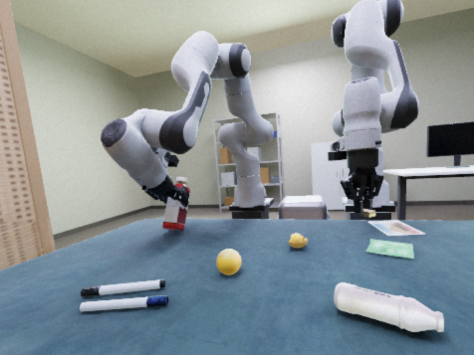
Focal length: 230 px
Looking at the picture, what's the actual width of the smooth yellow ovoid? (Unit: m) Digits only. 0.048
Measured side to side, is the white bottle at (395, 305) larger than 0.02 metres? yes
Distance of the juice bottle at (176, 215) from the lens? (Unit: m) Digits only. 0.750
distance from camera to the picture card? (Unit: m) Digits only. 0.693
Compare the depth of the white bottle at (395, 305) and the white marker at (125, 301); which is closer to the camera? white bottle
